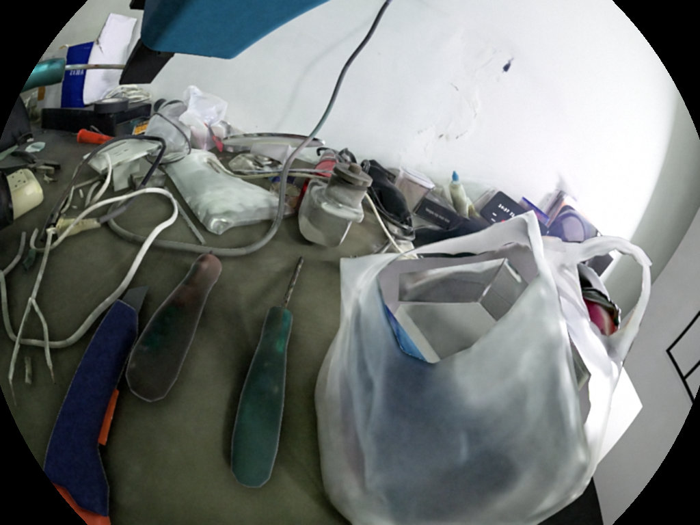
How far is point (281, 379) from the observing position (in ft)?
0.46

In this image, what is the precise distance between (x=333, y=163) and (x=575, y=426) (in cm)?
38.5

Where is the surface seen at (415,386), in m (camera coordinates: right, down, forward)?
(0.019, 0.037, 0.068)

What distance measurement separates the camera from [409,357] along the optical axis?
0.07 meters

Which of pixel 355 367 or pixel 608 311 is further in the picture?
pixel 608 311

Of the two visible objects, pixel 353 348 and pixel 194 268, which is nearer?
pixel 353 348

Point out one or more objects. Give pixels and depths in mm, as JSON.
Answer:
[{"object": "white plastic bag", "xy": [478, 441], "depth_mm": 50}, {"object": "dark green screwdriver", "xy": [272, 349], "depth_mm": 151}, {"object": "blue utility knife", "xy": [111, 360], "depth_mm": 95}, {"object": "glue bottle", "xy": [455, 193], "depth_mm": 512}]

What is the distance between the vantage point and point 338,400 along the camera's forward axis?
0.370 ft

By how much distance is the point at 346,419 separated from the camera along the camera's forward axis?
0.319 feet

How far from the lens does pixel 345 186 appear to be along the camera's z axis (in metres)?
0.25

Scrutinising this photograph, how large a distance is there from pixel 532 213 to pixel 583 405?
14.1 centimetres

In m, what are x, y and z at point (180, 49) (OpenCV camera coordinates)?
(-0.059, -0.075, 0.053)

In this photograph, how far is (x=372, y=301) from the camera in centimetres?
8.1

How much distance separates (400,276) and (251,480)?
0.418 ft

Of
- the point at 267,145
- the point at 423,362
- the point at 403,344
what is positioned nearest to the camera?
the point at 423,362

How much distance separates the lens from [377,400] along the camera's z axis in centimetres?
7.3

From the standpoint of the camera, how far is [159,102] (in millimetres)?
368

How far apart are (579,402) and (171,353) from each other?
0.586 ft
